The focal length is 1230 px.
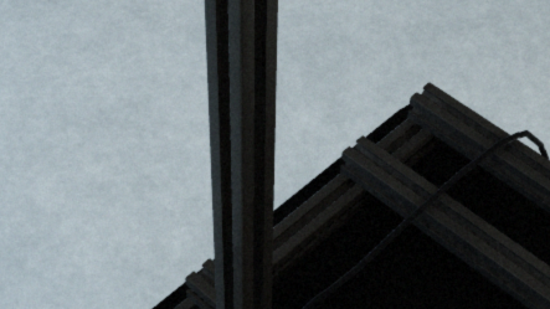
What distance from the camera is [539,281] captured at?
28.19 inches

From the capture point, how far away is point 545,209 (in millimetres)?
766

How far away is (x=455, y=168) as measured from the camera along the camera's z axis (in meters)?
0.815

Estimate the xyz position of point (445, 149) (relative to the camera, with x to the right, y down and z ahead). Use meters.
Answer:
(0.113, -0.003, 0.826)

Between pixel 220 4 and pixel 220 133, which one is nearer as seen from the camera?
pixel 220 4

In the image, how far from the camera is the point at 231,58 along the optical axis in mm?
463

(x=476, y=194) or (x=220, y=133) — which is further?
(x=476, y=194)

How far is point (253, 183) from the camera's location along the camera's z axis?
21.03 inches

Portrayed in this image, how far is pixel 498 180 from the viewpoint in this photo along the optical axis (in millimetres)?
809

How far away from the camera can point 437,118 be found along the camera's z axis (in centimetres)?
79.3

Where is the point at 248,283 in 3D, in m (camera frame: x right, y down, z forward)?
(-0.012, 0.060, 0.573)

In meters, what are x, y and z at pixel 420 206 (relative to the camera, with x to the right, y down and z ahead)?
(0.086, 0.031, 0.734)

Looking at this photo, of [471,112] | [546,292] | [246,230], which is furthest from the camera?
[471,112]

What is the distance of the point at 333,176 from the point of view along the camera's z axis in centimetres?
80.9

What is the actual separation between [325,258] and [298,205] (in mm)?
45

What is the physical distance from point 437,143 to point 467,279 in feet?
0.358

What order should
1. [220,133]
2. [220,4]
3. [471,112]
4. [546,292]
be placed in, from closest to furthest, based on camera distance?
[220,4]
[220,133]
[546,292]
[471,112]

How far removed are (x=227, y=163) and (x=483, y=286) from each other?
0.284m

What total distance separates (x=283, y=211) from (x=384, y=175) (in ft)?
0.239

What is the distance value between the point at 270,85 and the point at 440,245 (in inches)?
12.56

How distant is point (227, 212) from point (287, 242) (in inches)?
7.98

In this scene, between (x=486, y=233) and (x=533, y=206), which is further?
(x=533, y=206)

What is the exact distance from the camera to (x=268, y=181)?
53.0 centimetres
